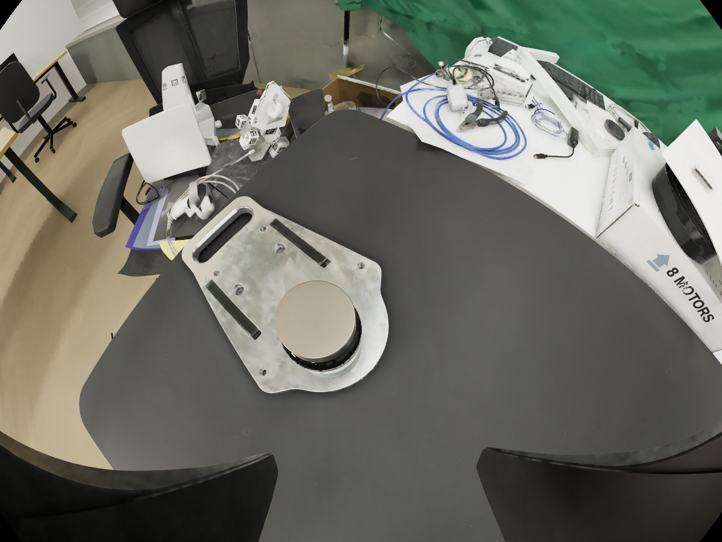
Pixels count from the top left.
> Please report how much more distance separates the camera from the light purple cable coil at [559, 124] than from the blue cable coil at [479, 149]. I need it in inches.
2.9
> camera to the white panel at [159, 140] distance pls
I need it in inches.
22.9
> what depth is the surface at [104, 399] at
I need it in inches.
10.8
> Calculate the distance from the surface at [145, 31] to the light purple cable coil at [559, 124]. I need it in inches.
48.4
